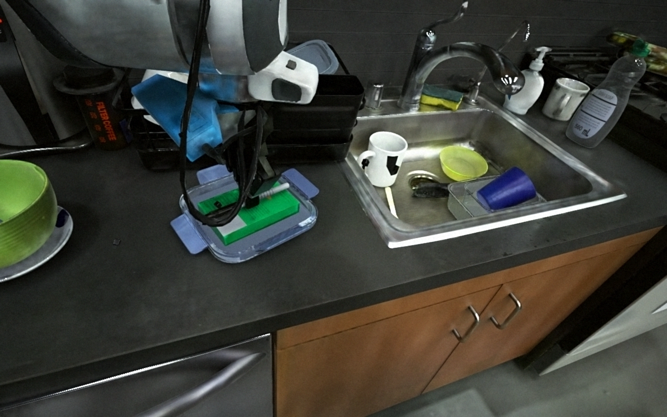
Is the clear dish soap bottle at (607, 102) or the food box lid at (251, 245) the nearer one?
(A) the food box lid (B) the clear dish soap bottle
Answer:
(A)
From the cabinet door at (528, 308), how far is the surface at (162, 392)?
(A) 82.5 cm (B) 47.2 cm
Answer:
(A)
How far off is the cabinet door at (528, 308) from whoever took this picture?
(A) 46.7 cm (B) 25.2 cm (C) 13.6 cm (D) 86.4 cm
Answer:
(D)
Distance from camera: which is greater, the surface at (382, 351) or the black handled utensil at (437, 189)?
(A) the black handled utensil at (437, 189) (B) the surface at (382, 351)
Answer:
(A)
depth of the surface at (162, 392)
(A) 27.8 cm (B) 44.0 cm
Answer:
(B)
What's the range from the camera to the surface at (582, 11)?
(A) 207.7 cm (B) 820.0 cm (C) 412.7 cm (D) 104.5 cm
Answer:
(D)
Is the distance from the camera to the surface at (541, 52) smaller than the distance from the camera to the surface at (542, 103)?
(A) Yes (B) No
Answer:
(A)
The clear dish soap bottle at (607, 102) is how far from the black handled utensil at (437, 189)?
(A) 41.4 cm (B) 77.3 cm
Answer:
(A)
